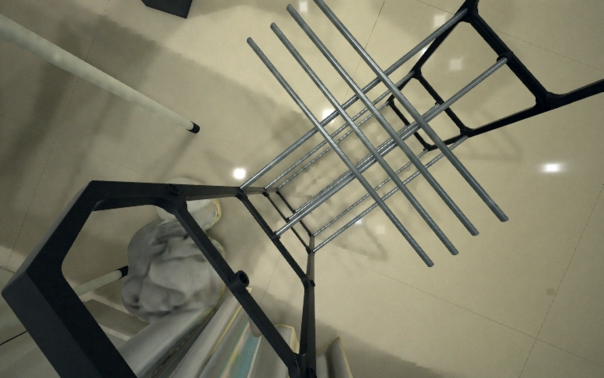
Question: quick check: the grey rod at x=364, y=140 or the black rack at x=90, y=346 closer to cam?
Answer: Closer: the black rack

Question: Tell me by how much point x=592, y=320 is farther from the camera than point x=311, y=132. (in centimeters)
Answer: Roughly 27.3 cm.

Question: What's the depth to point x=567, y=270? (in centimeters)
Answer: It's 53.5 cm away.

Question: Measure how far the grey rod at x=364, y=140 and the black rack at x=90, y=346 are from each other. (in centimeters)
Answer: About 26.9 cm.

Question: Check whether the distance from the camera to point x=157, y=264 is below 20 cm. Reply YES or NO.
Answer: NO

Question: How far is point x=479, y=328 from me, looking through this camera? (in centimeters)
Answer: 54.3 cm or so.

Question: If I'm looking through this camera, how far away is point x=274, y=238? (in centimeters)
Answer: 26.2 cm, roughly.

